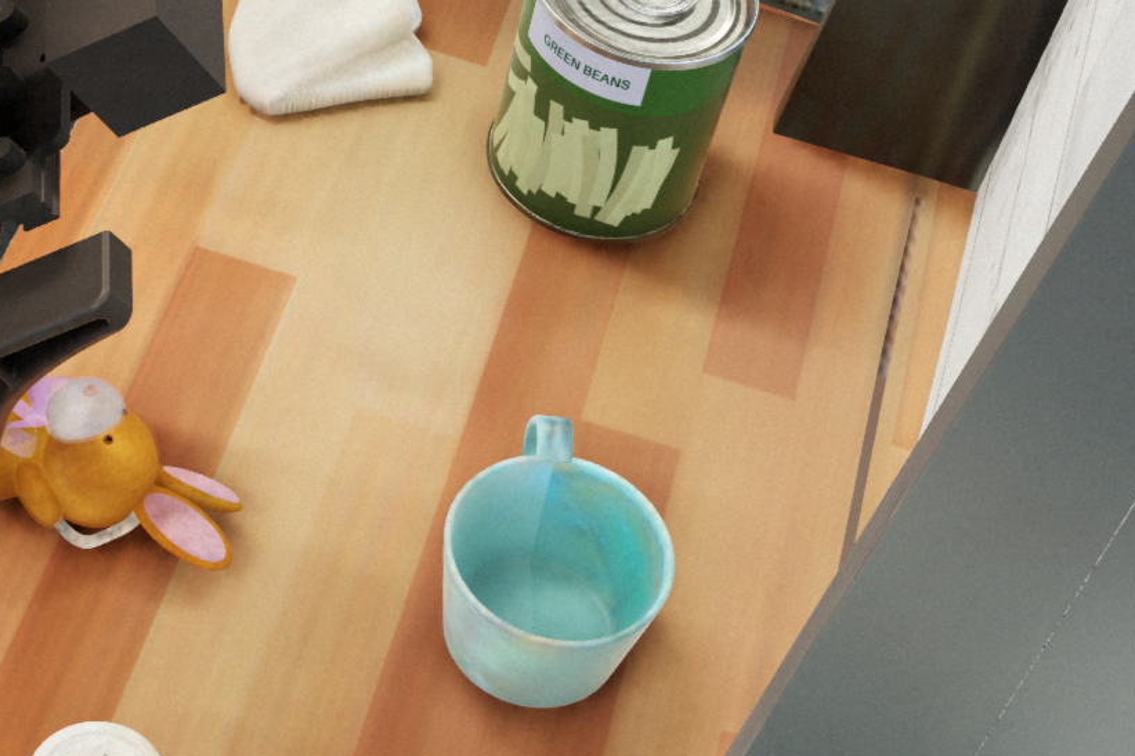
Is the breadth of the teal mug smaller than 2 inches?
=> No
